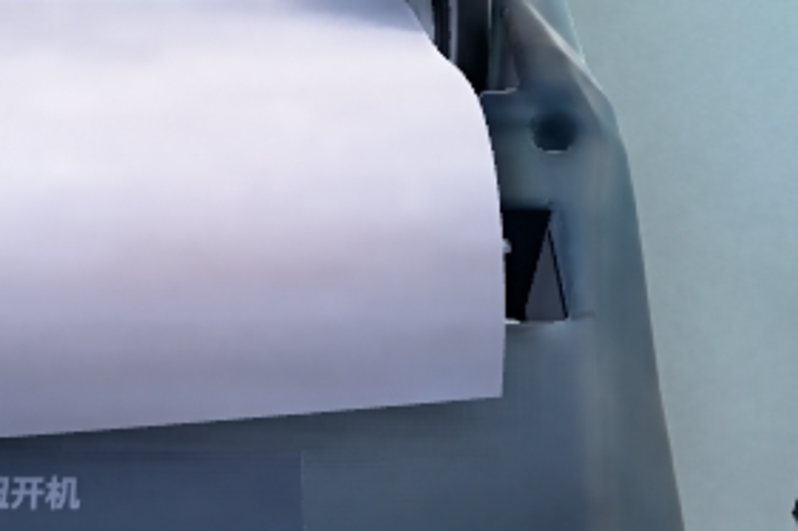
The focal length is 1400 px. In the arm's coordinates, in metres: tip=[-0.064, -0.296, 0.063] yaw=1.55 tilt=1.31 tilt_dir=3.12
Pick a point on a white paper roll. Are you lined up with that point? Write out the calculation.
White paper roll: pixel (120, 185)
Going straight down, the gripper lands at: (146, 421)
Error right in the picture ≈ -0.002 m
Error up in the picture ≈ 0.014 m
Picture right, in the arm's axes = (cos(yaw), sin(yaw)) = (cos(1.55), sin(1.55)) = (0.021, 1.000)
Picture up, in the arm's axes = (-sin(yaw), cos(yaw)) = (-1.000, 0.021)
Move = error right × picture right + error up × picture up = -0.002 × (0.021, 1.000) + 0.014 × (-1.000, 0.021) = (-0.014, -0.002) m
Target = tip + move = (-0.064, -0.296) + (-0.014, -0.002) = (-0.078, -0.298) m
Length of the move = √((-0.014)² + (-0.002)²) = 0.014 m
Lined up (within 0.02 m)? 0.014 < 0.02, so yes
